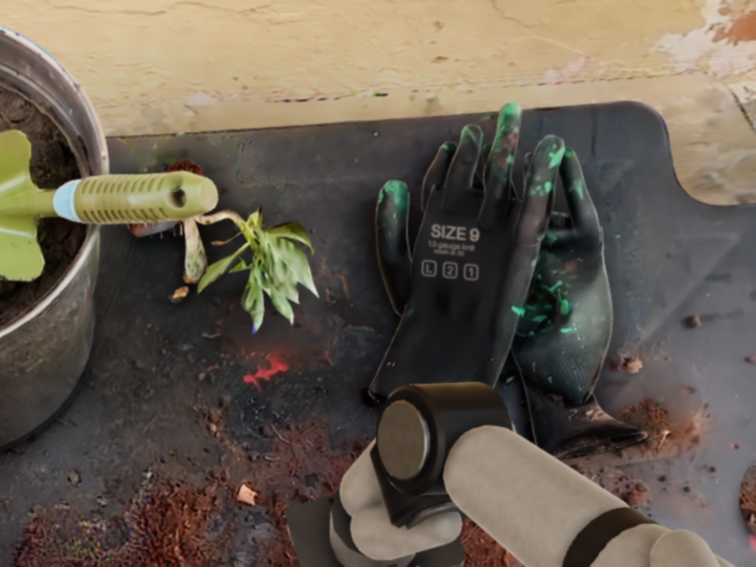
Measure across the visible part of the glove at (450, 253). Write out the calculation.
True size ≈ 11.5 cm
Opposite edges: (376, 239), (533, 270)
Size in pixels = √((533 - 376)² + (270 - 239)²) = 160 px
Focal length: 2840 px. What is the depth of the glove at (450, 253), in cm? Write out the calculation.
Distance = focal length × true size / size in pixels = 2840 × 11.5 / 160 = 204.1 cm
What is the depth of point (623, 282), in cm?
198.8
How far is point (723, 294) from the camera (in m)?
1.981
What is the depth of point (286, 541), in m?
1.906
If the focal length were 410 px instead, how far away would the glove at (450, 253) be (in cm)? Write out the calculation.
Distance = focal length × true size / size in pixels = 410 × 11.5 / 160 = 29.5 cm
